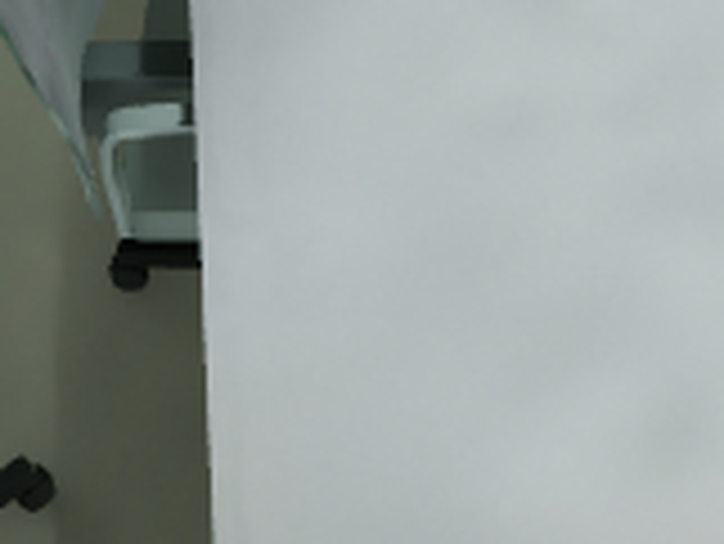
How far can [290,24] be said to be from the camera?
6.645 feet

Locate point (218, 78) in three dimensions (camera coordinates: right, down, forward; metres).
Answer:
(-0.154, -0.207, 1.983)

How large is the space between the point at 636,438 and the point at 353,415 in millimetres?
259

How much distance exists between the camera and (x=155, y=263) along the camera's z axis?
268.1cm

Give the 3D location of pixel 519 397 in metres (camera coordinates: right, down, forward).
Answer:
(0.145, 0.116, 1.723)

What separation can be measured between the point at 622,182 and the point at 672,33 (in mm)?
215

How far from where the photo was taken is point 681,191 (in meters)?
1.857

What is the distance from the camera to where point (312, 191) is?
74.16 inches

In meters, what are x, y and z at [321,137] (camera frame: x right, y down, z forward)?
(-0.042, -0.140, 1.926)

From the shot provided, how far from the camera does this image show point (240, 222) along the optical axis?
186.5cm

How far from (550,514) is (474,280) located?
0.264 m

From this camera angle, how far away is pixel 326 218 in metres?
1.862

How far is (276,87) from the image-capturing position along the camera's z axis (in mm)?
1971

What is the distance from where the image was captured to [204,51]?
2008 mm

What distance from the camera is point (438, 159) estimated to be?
1.899m
